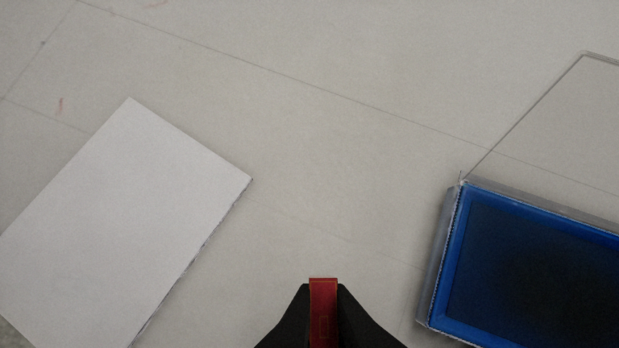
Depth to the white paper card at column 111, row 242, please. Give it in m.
Close to 0.181 meters.
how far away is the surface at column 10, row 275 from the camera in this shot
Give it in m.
Approximately 0.176 meters.
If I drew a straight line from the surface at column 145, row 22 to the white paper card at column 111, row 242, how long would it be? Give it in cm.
Straight line: 16.1 centimeters.
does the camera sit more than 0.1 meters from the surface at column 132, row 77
Yes
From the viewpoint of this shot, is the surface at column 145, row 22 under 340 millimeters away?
Yes
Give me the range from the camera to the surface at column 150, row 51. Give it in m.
Somewhere near 0.217 meters.
